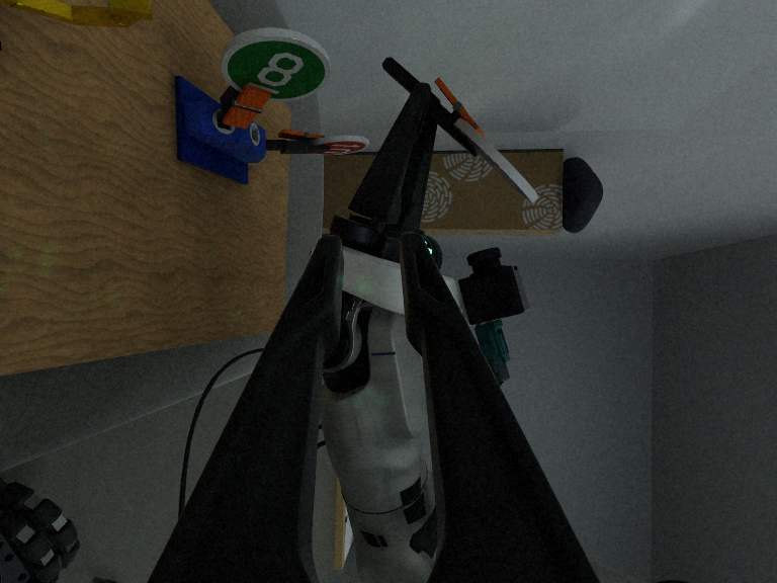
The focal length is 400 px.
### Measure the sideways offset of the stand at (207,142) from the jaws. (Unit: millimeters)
left: 125 millimeters

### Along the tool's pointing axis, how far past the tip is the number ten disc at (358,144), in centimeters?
roughly 29.1 centimeters

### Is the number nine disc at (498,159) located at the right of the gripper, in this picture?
yes

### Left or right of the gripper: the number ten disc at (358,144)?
left

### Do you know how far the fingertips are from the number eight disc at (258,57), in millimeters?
roughly 180 millimeters

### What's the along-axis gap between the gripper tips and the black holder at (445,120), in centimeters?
roughly 14.7 centimeters

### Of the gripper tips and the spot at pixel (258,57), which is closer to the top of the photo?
the spot at pixel (258,57)

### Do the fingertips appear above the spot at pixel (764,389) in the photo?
yes

